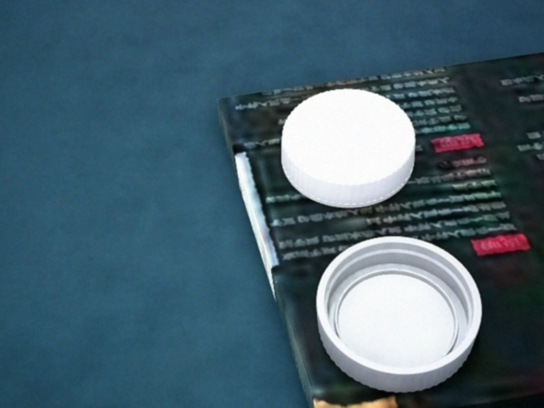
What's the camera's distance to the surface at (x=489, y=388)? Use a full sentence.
The estimated depth of the surface at (x=489, y=388) from the camera is 20.9 cm.
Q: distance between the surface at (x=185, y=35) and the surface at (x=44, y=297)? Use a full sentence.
A straight line from the surface at (x=185, y=35) to the surface at (x=44, y=297) would be 11.6 cm long.
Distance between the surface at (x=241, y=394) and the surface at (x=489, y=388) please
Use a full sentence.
The segment joining the surface at (x=241, y=394) and the surface at (x=489, y=388) has a length of 6.2 cm.
